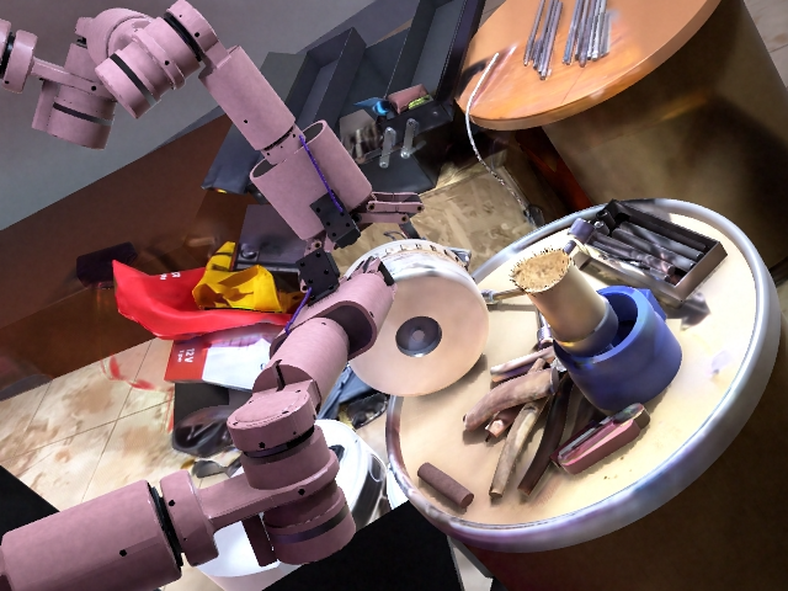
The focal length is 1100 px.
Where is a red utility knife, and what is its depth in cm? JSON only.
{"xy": [603, 445], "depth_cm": 90.1}
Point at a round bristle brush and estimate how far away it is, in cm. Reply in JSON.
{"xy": [549, 286], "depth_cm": 86.5}
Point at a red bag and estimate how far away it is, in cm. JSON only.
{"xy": [175, 309], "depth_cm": 222.7}
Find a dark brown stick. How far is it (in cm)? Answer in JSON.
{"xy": [532, 474], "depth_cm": 92.9}
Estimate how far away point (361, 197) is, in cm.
105.1
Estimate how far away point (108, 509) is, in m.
0.669
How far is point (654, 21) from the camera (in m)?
1.488
